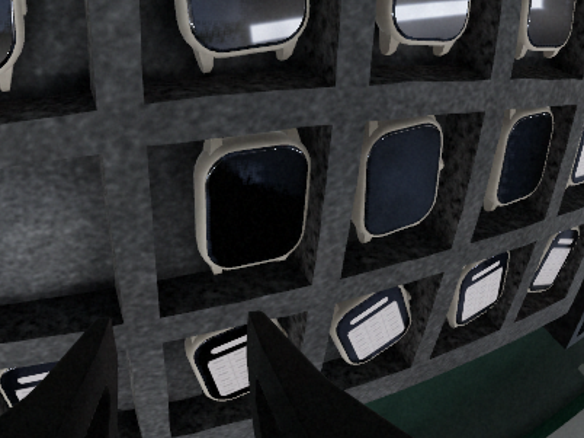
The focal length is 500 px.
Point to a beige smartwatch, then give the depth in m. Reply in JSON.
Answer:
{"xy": [246, 226], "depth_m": 0.162}

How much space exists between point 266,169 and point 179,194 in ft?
0.100

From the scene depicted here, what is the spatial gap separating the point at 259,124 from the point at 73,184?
0.060m

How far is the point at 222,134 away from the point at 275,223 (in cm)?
4.4

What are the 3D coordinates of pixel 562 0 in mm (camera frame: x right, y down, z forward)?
(120, -89, 178)

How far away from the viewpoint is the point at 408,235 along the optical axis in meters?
0.214

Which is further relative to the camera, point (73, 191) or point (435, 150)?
point (435, 150)

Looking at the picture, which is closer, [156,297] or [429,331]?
[156,297]

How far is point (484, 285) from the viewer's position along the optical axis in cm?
25.1

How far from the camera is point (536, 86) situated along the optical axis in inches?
7.20

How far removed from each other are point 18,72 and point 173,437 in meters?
0.159

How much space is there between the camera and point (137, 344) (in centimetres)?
15.9

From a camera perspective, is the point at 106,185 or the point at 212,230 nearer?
the point at 106,185

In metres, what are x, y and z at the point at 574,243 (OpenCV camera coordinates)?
(0.181, 0.017, 0.282)

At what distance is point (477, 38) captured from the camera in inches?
6.68

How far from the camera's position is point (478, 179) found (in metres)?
0.193

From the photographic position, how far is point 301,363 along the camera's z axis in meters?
0.080

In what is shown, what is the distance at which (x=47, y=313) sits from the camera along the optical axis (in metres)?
0.151
